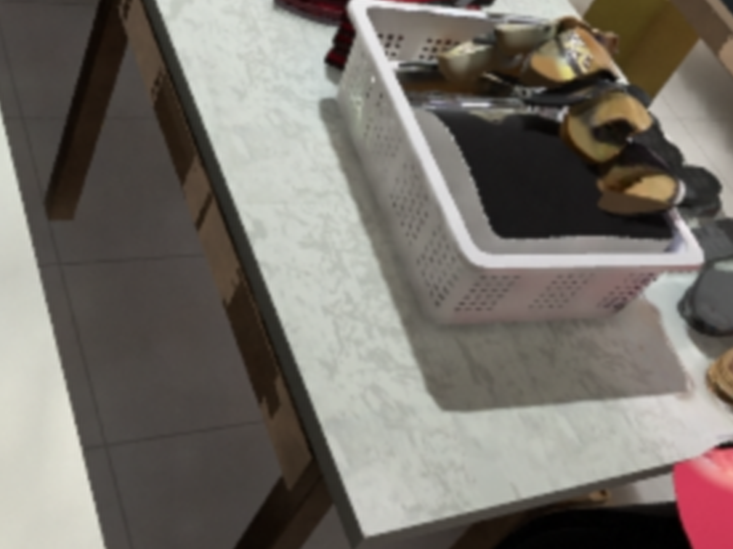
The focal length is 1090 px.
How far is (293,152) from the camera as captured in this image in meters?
1.37

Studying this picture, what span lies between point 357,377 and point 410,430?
7.8 cm

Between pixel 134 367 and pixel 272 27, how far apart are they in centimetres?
71.4

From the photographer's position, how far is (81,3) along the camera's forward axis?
8.138ft

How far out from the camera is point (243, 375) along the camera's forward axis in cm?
201.2

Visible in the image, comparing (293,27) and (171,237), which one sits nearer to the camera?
(293,27)

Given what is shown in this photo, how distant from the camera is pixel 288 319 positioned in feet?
3.92

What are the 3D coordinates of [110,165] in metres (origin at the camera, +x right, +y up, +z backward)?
(-0.523, 0.222, -2.203)

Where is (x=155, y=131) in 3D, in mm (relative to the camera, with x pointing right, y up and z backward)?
(-454, 308, -2314)

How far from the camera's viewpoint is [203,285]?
2.10 metres

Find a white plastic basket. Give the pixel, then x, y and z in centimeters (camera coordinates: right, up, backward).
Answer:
[381,17], at (1.8, 33.5, -139.6)

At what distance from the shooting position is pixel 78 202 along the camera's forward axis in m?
2.05

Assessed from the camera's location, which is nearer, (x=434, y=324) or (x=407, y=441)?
(x=407, y=441)

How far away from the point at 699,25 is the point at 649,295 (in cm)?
83.3

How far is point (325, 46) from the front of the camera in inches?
60.32

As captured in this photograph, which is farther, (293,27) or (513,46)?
(293,27)

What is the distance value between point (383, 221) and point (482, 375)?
230 millimetres

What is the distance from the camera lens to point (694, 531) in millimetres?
1216
